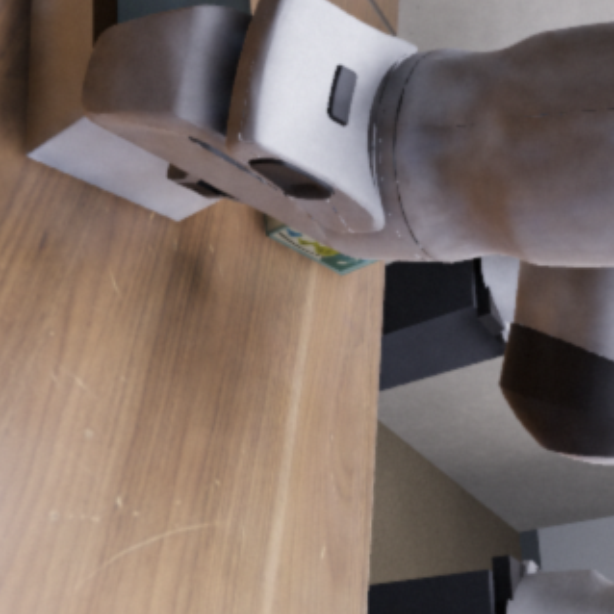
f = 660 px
Question: Measure how much further back point (x=305, y=464) is relative to point (x=414, y=93). In meters, please. Round it.
Answer: 0.26 m

Question: Compute the depth of point (x=120, y=426) in camera coordinates. In meters, please. Round it.
Answer: 0.38 m

Question: From the camera, how far is point (x=162, y=214)? In meters, please. Round it.
Answer: 0.46 m

Question: How far do you reckon point (x=414, y=93) is from point (x=305, y=464)? In meters, please. Round it.
Answer: 0.33 m

Question: Is point (x=401, y=368) nearer the camera than point (x=0, y=14), or is it the reverse?
Answer: point (x=0, y=14)

Question: Say the depth of point (x=262, y=4). In meters, please. Round it.
Answer: 0.24 m

Question: For the log: distance between point (x=0, y=14) and point (x=401, y=368)? In meters, please. Round it.
Answer: 0.78 m

Question: Straight-line distance, point (x=262, y=4) to point (x=120, y=426)? In meters, please. Round it.
Answer: 0.24 m

